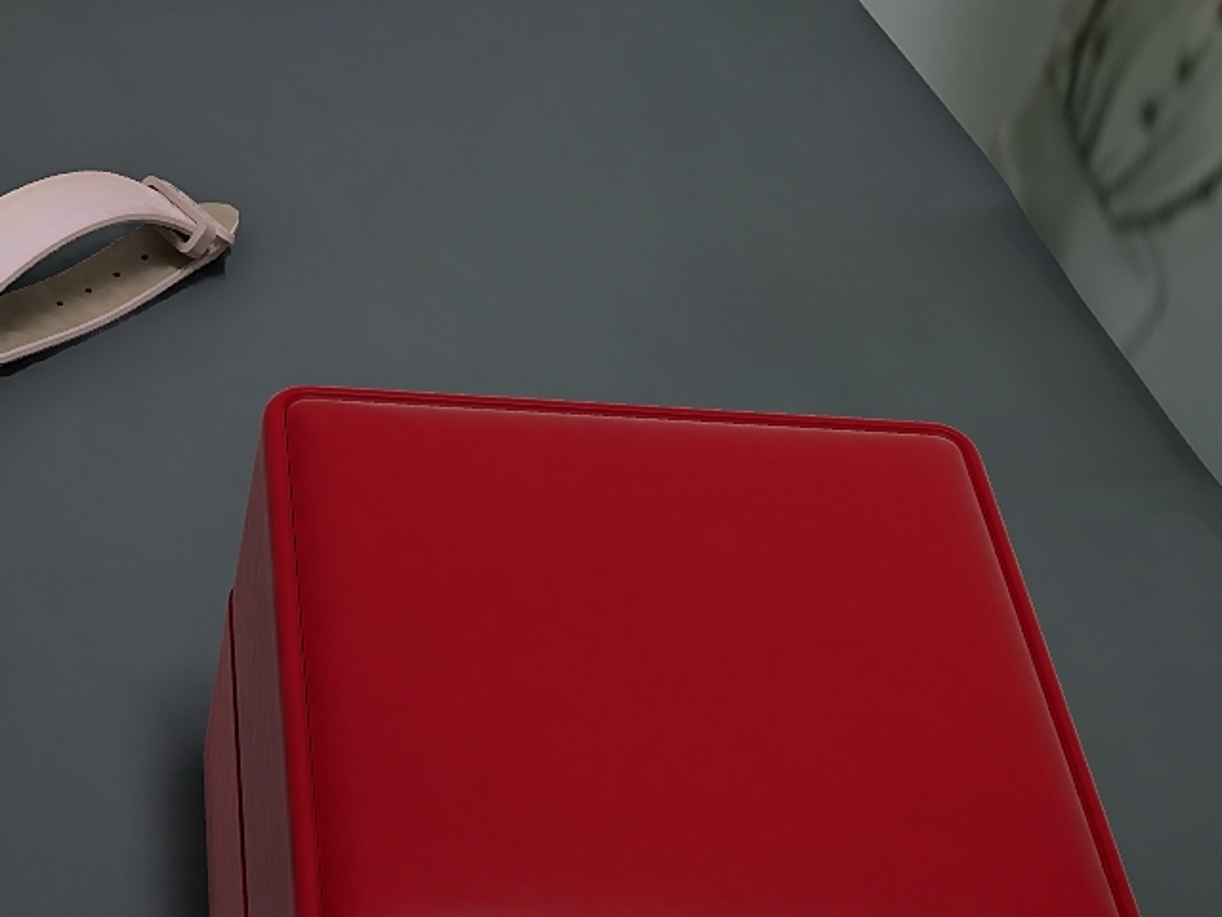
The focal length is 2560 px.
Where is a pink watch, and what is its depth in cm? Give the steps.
Position in the image: (88, 308)
Endpoints: (75, 172), (128, 313)
Apparent span = √((128 - 75)² + (313 - 172)²) = 151 px
Real span ≈ 2.7 cm
Depth = focal length × real span / apparent span = 2560 × 2.7 / 151 = 45.8 cm
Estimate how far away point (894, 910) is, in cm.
29.9
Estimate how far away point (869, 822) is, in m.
0.307
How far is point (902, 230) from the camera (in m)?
0.531
